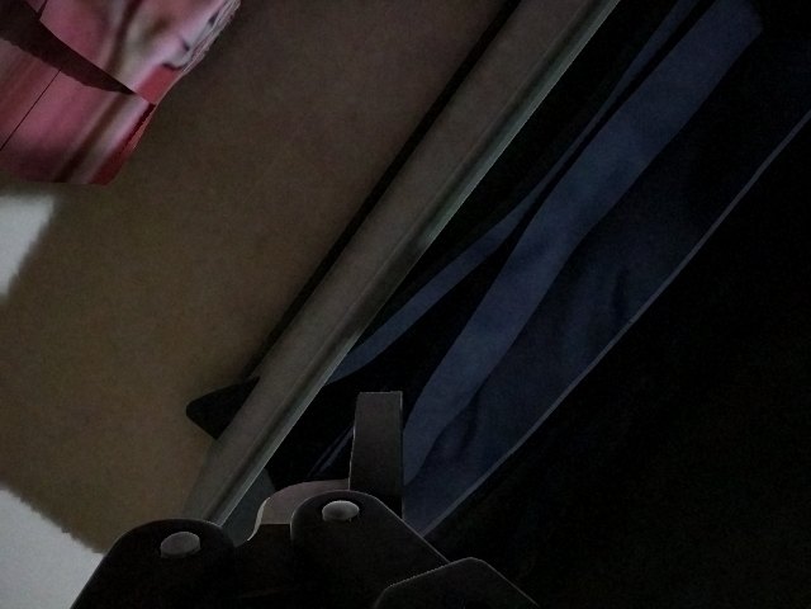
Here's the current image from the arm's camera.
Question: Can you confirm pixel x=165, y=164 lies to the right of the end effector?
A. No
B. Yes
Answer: A. No

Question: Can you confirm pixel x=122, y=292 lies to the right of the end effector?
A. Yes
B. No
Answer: B. No

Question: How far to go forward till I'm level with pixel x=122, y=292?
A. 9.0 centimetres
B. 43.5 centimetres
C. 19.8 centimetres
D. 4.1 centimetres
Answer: C. 19.8 centimetres

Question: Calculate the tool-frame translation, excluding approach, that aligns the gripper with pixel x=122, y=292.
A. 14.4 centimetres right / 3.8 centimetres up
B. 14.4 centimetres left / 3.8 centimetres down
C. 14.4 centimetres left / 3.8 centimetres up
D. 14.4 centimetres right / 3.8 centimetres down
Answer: B. 14.4 centimetres left / 3.8 centimetres down

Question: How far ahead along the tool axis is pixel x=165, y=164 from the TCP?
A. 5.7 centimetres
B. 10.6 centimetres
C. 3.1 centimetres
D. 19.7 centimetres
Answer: D. 19.7 centimetres

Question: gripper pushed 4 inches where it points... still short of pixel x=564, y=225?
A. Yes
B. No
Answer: A. Yes

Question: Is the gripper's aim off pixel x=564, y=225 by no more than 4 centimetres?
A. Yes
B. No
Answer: A. Yes

